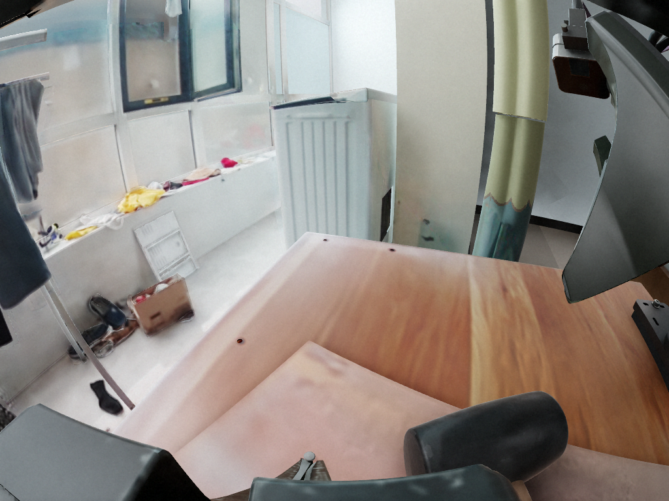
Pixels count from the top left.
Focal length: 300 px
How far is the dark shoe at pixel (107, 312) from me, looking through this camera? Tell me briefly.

I'd estimate 114.9 centimeters.

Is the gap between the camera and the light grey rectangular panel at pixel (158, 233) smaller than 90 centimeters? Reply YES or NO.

NO

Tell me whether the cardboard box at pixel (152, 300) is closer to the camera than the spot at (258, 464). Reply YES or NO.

NO

